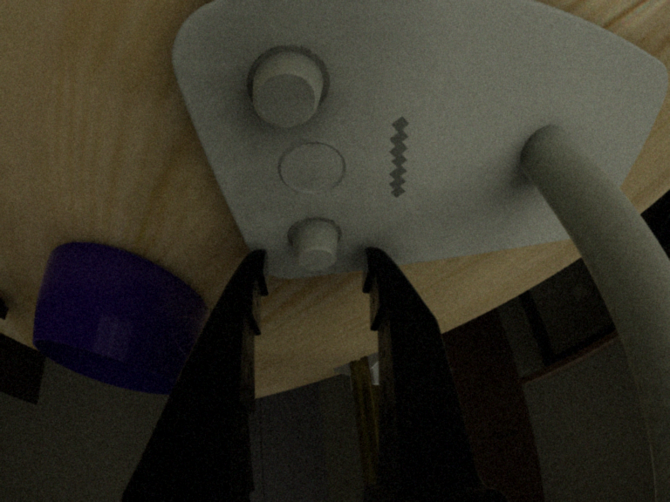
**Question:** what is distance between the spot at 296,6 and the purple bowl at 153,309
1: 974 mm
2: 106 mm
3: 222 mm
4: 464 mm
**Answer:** 2

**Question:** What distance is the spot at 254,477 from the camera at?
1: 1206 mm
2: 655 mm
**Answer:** 1

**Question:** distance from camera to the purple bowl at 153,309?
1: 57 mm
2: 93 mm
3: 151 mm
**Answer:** 2

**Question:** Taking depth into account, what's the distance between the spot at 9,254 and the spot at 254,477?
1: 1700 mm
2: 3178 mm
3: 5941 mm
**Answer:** 1

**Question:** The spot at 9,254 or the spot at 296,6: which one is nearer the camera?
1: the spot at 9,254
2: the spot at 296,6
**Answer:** 2

